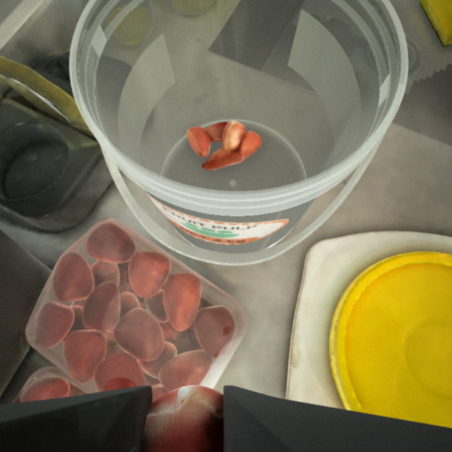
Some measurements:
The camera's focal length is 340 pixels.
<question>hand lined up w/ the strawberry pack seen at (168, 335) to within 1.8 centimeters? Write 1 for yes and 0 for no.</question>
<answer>0</answer>
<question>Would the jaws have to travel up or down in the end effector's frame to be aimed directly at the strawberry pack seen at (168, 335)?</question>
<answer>Down.</answer>
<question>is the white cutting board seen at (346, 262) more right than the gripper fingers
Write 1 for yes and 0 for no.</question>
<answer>1</answer>
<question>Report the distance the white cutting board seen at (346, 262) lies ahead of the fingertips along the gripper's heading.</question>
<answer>Approximately 22 centimeters.</answer>
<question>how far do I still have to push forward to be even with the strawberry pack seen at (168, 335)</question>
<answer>Approximately 16 centimeters.</answer>
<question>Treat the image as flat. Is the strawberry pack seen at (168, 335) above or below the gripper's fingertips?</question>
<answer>Above.</answer>
